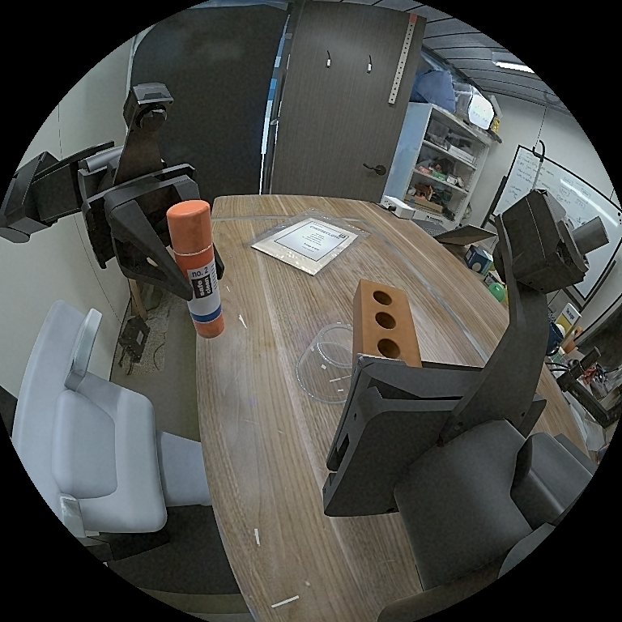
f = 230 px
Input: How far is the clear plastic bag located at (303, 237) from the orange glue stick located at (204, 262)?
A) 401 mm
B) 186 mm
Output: A)
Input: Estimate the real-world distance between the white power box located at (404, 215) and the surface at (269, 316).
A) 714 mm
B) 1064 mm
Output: A)
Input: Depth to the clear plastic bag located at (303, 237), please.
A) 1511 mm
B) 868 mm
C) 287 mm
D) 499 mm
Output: D)
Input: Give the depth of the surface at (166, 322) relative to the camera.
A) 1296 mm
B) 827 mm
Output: A)
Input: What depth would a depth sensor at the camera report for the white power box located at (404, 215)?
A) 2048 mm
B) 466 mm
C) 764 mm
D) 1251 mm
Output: C)
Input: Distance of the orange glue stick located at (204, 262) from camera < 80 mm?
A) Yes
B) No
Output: B)
